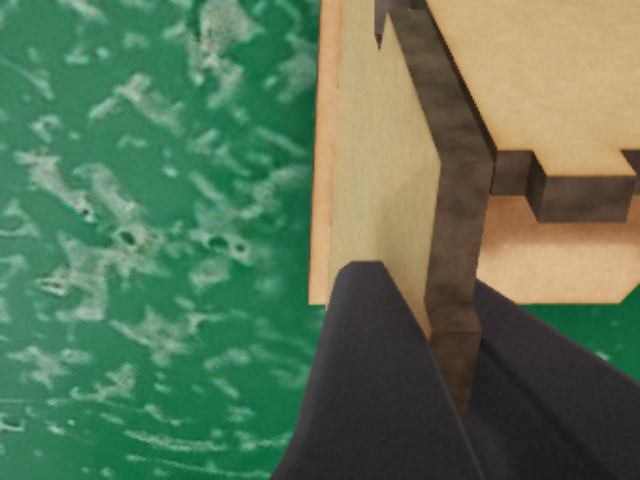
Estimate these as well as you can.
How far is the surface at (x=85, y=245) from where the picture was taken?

5.1 inches

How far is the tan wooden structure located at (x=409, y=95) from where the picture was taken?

2.4 inches

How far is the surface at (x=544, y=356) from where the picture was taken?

2.1 inches

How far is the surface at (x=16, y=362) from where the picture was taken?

5.6 inches

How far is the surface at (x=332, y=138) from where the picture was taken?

4.4 inches

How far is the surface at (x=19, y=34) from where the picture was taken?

4.4 inches

